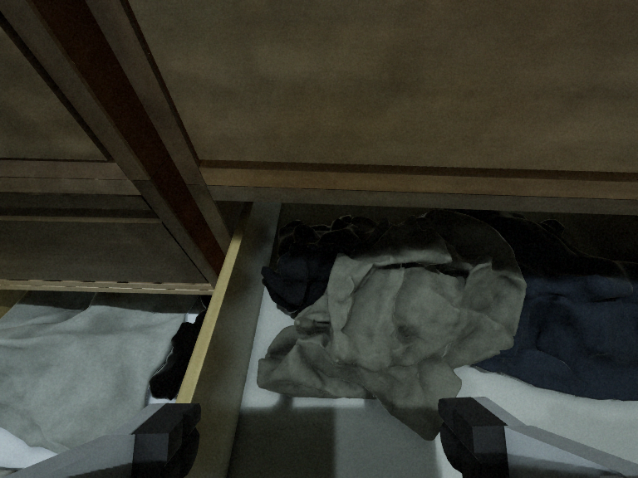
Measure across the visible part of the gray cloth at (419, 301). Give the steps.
True size ≈ 27.4 cm
Edge pixels: (356, 398), (474, 218)
Size in the image = √((474 − 356)² + (398 − 218)²) = 215 px
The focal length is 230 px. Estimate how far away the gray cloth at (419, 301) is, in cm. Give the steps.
Depth = focal length × true size ÷ size in the image = 230 × 27.4 ÷ 215 = 29.3 cm
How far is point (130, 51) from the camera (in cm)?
14.5
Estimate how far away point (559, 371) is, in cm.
28.5
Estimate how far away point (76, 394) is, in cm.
45.5
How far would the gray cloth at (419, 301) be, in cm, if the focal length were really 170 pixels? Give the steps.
Depth = focal length × true size ÷ size in the image = 170 × 27.4 ÷ 215 = 21.7 cm
